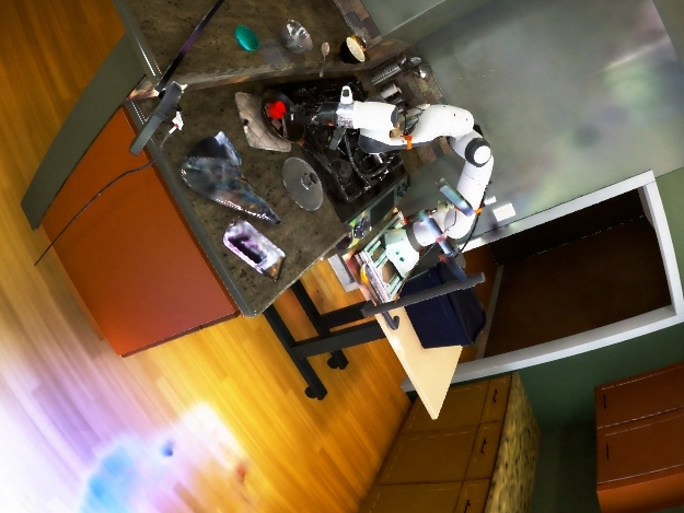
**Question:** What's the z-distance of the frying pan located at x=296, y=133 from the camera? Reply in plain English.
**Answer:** Along the camera's viewing axis, the frying pan located at x=296, y=133 is 140 cm out.

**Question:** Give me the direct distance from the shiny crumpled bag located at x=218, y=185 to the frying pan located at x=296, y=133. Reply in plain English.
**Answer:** Between the shiny crumpled bag located at x=218, y=185 and the frying pan located at x=296, y=133, the distance is 46 cm.

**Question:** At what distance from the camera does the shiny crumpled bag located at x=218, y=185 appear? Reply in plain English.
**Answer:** The camera's distance to the shiny crumpled bag located at x=218, y=185 comes out to 104 cm.

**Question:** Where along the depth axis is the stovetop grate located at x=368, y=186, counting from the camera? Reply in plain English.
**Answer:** In camera coordinates, the stovetop grate located at x=368, y=186 has a depth of 164 cm.

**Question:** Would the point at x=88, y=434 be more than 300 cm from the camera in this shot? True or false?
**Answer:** false

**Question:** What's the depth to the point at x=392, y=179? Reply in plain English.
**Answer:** From the lens, the point at x=392, y=179 is about 196 cm away.

